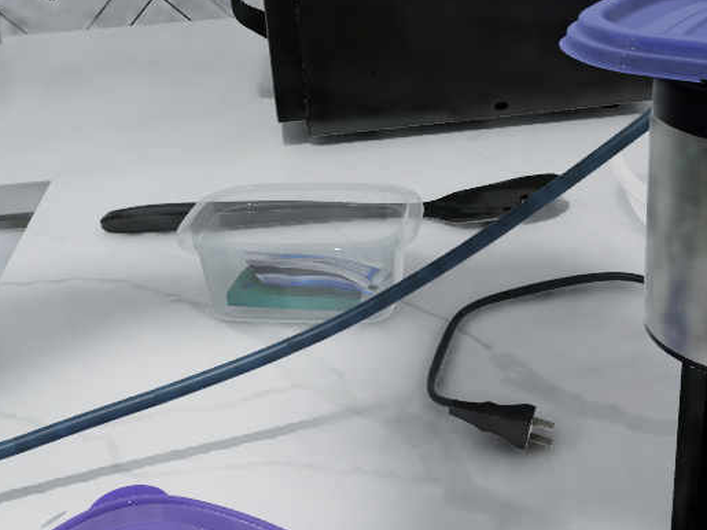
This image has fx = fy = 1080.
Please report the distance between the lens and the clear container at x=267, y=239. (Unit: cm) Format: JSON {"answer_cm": 77.1}
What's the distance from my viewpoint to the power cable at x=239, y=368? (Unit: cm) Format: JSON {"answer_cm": 55.4}
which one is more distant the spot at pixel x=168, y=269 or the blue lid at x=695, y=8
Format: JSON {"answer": "spot at pixel x=168, y=269"}
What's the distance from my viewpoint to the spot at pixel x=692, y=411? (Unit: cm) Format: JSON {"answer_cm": 40.1}
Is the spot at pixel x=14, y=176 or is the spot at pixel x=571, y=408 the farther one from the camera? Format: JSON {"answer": "spot at pixel x=14, y=176"}
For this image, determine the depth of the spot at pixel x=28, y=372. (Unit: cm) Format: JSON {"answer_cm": 67.6}
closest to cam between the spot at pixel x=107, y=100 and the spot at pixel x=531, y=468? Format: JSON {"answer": "spot at pixel x=531, y=468"}
